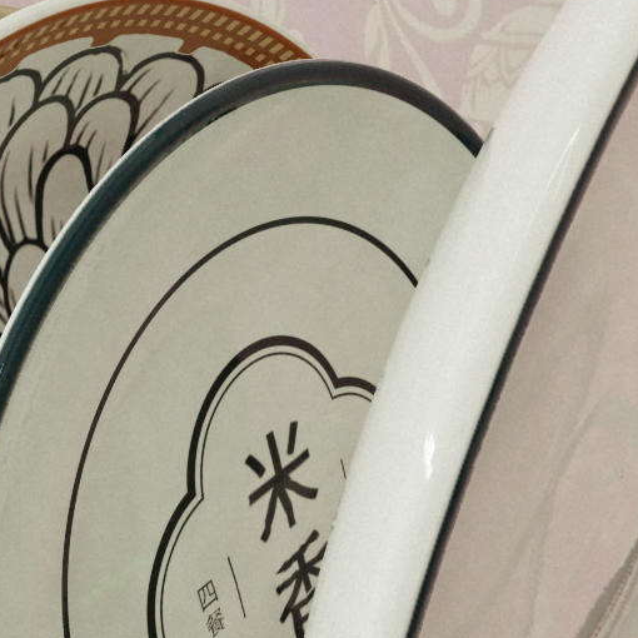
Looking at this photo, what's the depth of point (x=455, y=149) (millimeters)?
245

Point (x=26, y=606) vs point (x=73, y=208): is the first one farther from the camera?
No.

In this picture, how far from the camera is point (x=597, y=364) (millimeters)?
140

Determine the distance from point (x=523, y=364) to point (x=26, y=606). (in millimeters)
92

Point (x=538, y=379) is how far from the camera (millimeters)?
129

